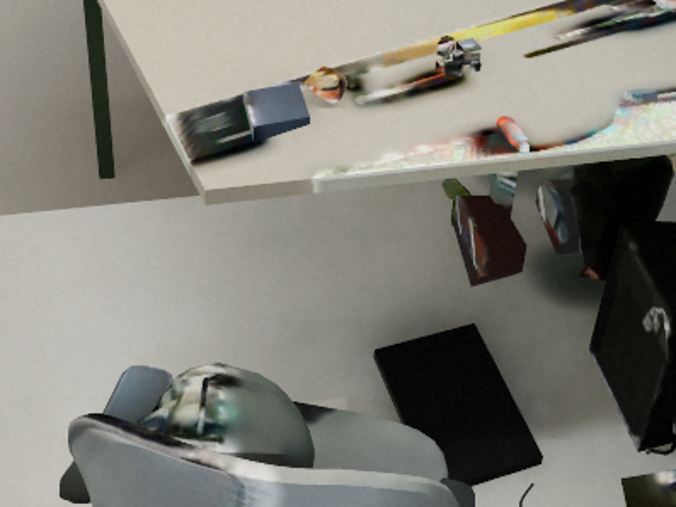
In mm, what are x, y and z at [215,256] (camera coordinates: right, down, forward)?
(-302, 5, 3382)

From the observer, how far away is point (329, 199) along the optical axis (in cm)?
355.9

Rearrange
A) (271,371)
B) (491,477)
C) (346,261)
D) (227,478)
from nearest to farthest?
(227,478) < (491,477) < (271,371) < (346,261)

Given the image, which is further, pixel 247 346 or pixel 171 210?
pixel 171 210

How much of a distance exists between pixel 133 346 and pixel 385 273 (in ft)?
2.106

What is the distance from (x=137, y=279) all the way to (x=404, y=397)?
739mm

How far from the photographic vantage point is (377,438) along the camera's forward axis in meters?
2.373

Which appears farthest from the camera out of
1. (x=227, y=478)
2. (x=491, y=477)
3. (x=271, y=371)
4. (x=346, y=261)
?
(x=346, y=261)

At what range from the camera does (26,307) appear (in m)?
3.228

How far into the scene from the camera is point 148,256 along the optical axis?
132.80 inches

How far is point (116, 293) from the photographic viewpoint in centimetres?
327.2

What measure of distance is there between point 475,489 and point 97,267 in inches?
42.97

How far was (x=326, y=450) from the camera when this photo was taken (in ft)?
7.698

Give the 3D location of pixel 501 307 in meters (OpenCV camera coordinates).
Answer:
(0.398, 0.131, 3.283)

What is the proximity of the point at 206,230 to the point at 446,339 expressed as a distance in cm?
70.3

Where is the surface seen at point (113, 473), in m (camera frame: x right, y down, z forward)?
(-0.294, 0.288, 1.819)

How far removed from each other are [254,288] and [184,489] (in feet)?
5.175

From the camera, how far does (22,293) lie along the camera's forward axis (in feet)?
10.698

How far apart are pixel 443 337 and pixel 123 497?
4.651 ft

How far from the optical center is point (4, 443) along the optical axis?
9.603ft

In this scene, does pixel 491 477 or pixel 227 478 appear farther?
pixel 491 477

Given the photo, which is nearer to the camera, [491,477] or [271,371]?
[491,477]

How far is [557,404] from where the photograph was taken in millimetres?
3056
